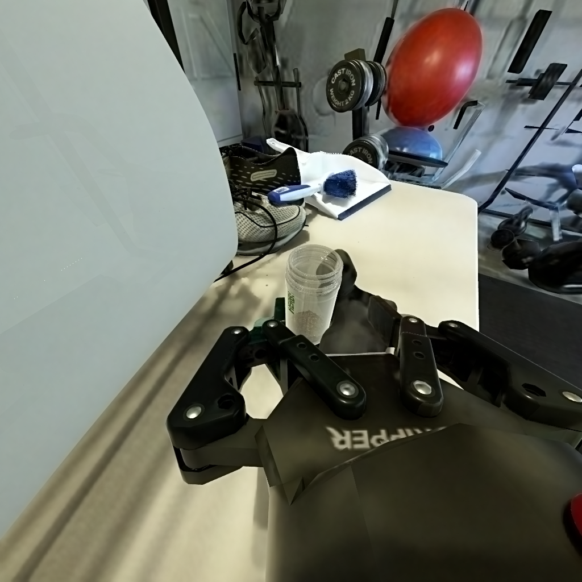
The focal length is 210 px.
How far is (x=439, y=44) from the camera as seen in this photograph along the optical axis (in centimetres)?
121.1

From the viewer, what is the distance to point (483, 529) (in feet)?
0.088

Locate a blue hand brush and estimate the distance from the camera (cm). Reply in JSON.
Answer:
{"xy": [341, 182], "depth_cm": 41.7}

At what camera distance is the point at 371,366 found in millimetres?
89

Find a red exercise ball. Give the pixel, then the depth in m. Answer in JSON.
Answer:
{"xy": [423, 87], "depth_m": 1.322}

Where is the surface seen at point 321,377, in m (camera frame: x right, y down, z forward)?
(0.011, 0.030, 0.074)

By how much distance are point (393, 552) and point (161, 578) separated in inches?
7.33

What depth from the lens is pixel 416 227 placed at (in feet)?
1.323

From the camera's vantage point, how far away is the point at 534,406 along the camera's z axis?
0.070 metres

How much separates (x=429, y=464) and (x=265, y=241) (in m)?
0.314

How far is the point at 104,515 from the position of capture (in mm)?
139

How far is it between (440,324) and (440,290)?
0.210 m

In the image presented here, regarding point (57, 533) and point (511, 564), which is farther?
point (57, 533)

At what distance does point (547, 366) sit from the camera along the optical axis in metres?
1.126

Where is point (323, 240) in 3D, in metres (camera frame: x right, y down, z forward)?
(0.056, -0.089, 0.368)

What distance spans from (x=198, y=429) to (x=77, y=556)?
0.557 ft

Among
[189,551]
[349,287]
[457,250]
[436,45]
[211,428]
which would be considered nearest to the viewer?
[211,428]

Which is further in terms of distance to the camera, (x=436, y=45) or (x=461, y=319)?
(x=436, y=45)

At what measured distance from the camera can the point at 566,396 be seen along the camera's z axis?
70mm
